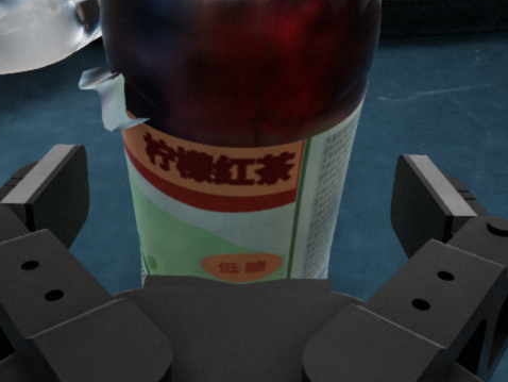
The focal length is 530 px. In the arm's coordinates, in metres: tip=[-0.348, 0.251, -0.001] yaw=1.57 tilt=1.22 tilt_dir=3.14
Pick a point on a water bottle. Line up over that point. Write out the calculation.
Water bottle: pixel (35, 26)
Where the gripper would land: (237, 323)
Error right in the picture ≈ -0.116 m
Error up in the picture ≈ 0.152 m
Picture right, in the arm's axes = (cos(yaw), sin(yaw)) = (cos(1.57), sin(1.57)) = (0.001, 1.000)
Picture up, in the arm's axes = (-sin(yaw), cos(yaw)) = (-1.000, 0.001)
Move = error right × picture right + error up × picture up = -0.116 × (0.001, 1.000) + 0.152 × (-1.000, 0.001) = (-0.152, -0.116) m
New position = tip + move = (-0.348, 0.251) + (-0.152, -0.116) = (-0.500, 0.135) m
Length of the move = √((-0.152)² + (-0.116)²) = 0.191 m
Already lined up (within 0.02 m)? 0.191 ≥ 0.02, so no
